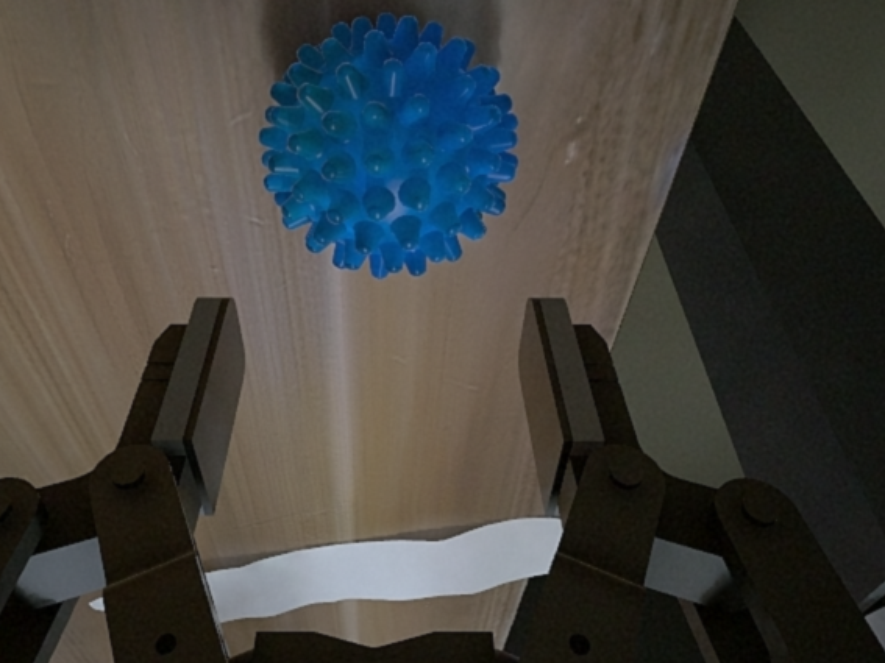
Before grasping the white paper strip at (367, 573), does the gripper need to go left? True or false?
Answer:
true
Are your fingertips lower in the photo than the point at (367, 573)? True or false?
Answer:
False.
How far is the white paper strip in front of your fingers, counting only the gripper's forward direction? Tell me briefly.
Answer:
Close to 4.6in.
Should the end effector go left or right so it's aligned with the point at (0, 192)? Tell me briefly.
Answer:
From what I can see, left.
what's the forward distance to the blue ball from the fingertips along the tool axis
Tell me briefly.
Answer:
Estimated 1.4in.
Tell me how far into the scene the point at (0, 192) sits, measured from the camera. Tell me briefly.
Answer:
About 9.7in.
